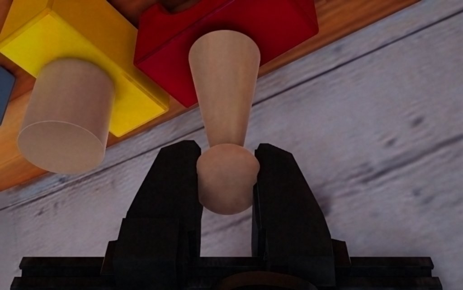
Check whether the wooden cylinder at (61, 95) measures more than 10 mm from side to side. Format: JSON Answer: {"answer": true}
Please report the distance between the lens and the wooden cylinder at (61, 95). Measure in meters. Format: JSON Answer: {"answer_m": 0.178}
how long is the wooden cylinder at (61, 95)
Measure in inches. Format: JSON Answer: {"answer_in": 1.6}
